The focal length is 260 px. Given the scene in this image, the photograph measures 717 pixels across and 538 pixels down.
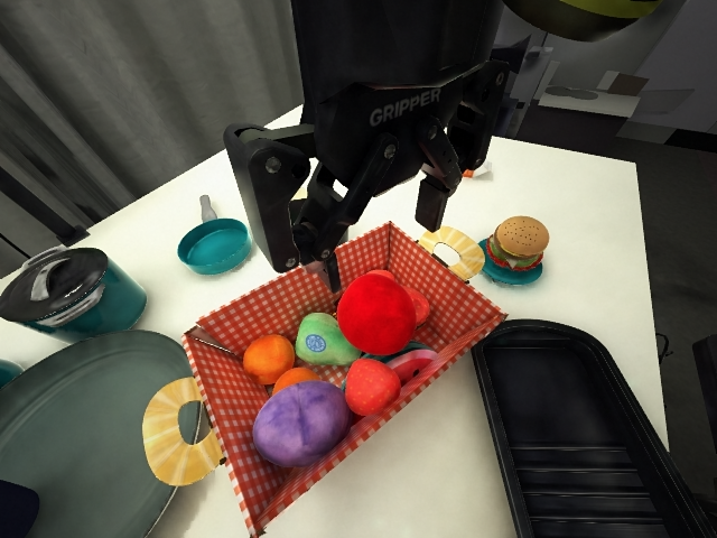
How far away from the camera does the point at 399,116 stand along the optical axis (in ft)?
0.365

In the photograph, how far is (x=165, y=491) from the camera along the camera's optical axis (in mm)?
251

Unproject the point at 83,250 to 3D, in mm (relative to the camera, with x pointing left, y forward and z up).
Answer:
(371, 353, 25)

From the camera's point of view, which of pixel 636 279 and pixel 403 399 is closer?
pixel 403 399

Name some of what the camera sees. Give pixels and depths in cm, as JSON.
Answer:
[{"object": "teal frying pan", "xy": [221, 241], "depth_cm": 47.1}, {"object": "large red plush toy", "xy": [390, 316], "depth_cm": 23.8}, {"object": "purple plush toy", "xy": [305, 408], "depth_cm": 21.8}, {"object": "teal pot", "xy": [119, 293], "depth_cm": 34.6}, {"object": "dark pot lid", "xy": [50, 286], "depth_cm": 30.7}, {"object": "plush orange", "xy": [278, 360], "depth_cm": 28.5}]

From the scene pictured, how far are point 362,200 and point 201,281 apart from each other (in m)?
0.395

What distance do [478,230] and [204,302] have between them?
46.9 centimetres

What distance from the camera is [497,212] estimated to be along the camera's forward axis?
1.624 feet

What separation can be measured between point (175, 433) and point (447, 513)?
0.244 m

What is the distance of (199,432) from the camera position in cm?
28.8

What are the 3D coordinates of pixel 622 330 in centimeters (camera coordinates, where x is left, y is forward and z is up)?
(-34.5, 34.1, -8.0)

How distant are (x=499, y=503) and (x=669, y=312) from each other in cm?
160.3

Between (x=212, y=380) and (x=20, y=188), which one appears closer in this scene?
(x=212, y=380)

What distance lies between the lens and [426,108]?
4.61 inches

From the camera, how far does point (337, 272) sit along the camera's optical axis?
0.514ft

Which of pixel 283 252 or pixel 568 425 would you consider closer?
pixel 283 252

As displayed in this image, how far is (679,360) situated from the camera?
106.0 cm

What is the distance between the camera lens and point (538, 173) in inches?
22.44
